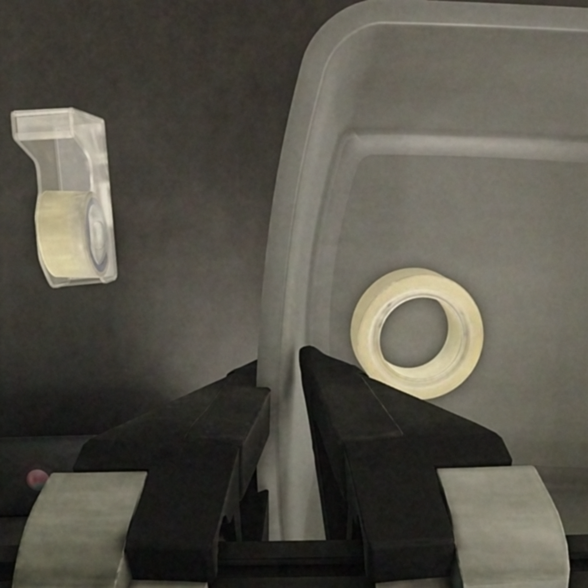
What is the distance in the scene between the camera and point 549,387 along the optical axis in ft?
0.70

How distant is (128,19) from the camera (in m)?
0.28

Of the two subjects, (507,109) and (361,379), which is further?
(507,109)

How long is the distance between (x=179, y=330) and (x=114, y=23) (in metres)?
0.15

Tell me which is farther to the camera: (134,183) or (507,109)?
(134,183)

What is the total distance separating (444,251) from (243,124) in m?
0.13

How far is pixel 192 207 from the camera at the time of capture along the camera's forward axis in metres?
0.29

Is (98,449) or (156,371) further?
(156,371)

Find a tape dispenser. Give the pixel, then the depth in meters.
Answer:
[58,160], 0.283 meters

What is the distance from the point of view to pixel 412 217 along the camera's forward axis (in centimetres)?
20.2

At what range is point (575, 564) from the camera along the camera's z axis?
0.09 meters

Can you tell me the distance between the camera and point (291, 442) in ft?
0.52

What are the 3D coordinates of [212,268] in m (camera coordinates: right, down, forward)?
(-0.040, -0.013, 0.295)

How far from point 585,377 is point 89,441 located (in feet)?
0.59

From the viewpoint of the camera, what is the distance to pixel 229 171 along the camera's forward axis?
0.29 metres

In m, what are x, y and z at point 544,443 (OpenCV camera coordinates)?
(0.091, 0.054, 0.216)

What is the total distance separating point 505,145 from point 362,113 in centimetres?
5.4

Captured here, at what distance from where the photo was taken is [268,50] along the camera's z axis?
0.28 metres
